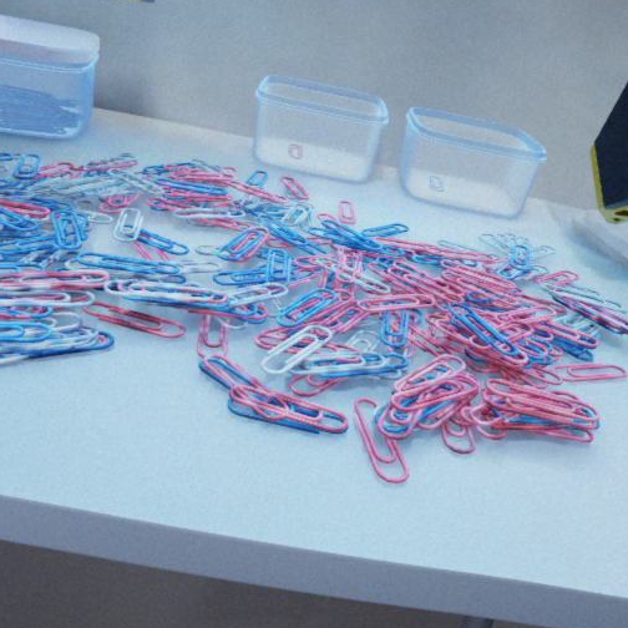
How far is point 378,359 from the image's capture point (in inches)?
7.04

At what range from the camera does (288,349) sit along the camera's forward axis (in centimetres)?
17.2

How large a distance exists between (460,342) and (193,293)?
0.087 meters

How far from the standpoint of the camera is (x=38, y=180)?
0.261 m

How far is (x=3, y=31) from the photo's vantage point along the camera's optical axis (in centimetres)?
30.5

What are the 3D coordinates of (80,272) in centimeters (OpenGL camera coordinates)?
(-6.9, 1.2, -18.4)

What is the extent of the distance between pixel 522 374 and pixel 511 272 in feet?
0.254

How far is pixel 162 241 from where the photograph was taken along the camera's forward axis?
22.8 cm

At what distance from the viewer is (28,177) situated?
24.6 cm

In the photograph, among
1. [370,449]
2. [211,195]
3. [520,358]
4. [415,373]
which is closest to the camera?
[370,449]

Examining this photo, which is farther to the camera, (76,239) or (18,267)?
(76,239)

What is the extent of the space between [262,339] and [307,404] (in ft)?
0.100

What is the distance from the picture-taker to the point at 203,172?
291mm

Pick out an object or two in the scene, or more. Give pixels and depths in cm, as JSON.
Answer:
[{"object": "clear container", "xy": [437, 150], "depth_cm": 32.8}]

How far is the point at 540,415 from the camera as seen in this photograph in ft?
0.534

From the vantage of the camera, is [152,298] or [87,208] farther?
[87,208]

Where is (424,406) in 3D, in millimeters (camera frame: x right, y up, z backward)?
(28, -24, -159)

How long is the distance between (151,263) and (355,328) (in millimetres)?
68
